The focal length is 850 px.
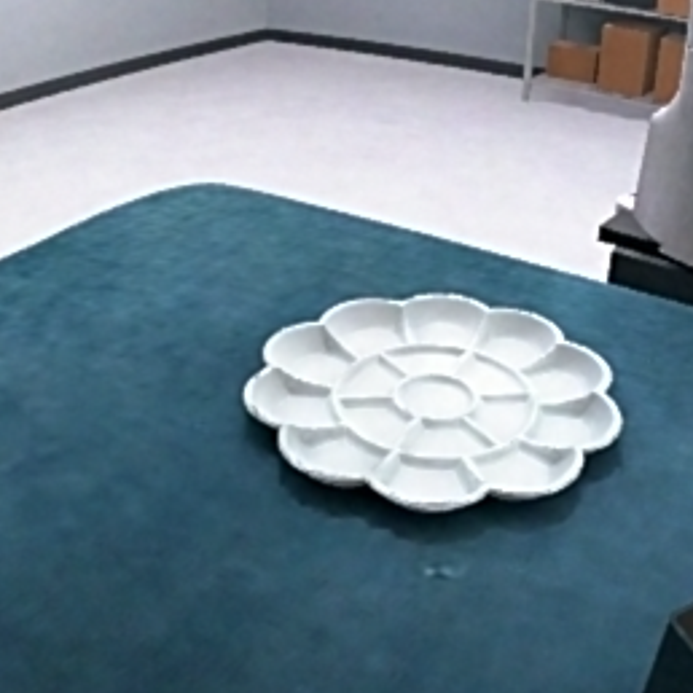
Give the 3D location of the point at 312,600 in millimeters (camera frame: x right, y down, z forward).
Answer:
(-13, 91, 297)

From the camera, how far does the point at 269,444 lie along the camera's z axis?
378 millimetres

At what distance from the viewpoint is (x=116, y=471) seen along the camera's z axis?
1.177 feet

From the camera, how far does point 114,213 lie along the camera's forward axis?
2.022 ft

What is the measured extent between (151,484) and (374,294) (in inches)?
8.04

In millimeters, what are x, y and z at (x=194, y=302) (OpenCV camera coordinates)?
(-90, -26, 495)

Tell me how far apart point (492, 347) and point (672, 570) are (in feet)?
0.577

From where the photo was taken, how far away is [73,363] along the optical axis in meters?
0.434

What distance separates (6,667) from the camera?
0.264 metres

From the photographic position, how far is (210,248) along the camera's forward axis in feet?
1.842

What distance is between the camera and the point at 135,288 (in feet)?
1.671

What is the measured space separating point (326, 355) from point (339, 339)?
0.054 ft

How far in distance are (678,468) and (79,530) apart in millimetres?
259

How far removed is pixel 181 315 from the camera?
480mm
